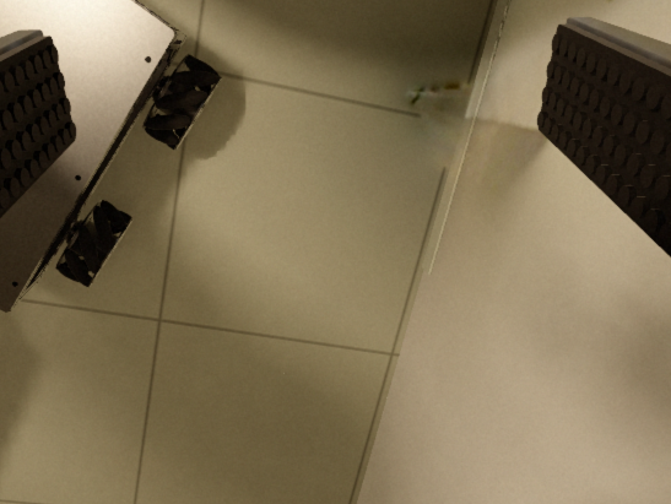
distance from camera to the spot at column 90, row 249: 44.7 inches
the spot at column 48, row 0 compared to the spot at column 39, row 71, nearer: the spot at column 39, row 71
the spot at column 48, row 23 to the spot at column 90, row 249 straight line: 16.9 inches
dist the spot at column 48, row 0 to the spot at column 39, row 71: 37.0 inches
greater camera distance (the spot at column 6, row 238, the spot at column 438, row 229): the spot at column 438, row 229
